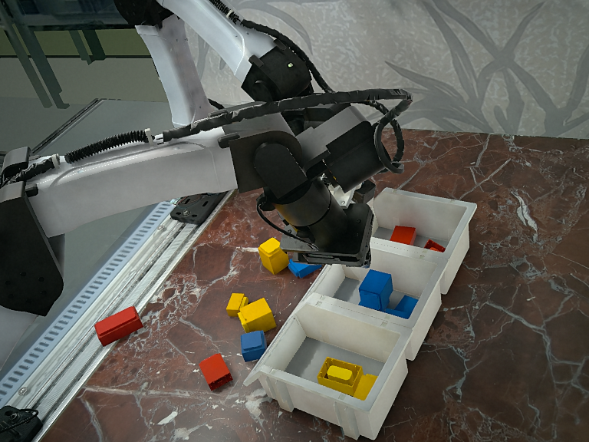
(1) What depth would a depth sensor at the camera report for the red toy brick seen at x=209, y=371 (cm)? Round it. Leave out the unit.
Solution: 77
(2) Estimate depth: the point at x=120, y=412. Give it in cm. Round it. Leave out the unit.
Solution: 77
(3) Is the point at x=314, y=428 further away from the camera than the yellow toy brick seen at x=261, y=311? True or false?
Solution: false
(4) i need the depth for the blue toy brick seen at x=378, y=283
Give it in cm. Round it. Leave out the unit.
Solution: 78
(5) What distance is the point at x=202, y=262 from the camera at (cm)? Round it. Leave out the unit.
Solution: 97
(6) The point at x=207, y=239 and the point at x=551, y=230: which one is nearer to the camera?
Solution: point at x=551, y=230
